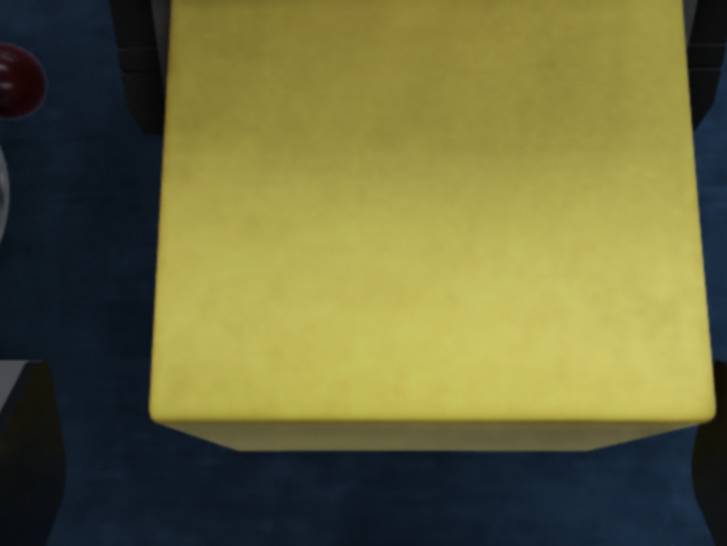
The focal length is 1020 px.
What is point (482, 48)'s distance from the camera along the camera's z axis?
0.448 feet

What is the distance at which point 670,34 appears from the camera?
0.449 ft

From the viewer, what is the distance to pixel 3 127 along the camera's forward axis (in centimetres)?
30.0

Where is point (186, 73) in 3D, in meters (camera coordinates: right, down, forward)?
(-0.024, -0.027, 0.136)

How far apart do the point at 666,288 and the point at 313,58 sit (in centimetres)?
5.5

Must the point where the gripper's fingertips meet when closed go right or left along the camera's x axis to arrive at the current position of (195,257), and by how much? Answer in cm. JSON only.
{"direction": "left", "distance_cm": 2.3}

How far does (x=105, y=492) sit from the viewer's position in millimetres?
278

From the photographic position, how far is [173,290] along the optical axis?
129mm

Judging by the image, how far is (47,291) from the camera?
28.9 cm

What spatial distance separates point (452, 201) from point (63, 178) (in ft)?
0.634

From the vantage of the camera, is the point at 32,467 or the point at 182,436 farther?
the point at 182,436

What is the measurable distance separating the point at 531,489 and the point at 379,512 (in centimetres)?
4.1

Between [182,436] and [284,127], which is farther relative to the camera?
[182,436]

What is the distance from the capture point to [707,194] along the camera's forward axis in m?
0.293

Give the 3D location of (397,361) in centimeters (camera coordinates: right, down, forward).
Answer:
(0.4, 1.1, 12.6)

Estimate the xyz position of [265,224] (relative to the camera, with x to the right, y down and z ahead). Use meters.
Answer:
(-0.013, -0.006, 0.131)

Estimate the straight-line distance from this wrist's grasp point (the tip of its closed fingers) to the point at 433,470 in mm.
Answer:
143

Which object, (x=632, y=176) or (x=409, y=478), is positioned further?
(x=409, y=478)

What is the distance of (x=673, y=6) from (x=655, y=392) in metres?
0.053

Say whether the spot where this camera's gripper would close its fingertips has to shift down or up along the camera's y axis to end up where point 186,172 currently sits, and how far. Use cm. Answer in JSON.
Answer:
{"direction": "up", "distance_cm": 2.9}

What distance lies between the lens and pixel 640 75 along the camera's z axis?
0.445ft

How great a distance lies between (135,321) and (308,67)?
16.7cm

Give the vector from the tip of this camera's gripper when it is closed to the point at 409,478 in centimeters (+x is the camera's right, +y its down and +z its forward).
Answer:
(1.1, 3.9, 13.7)

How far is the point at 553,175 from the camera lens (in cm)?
13.2
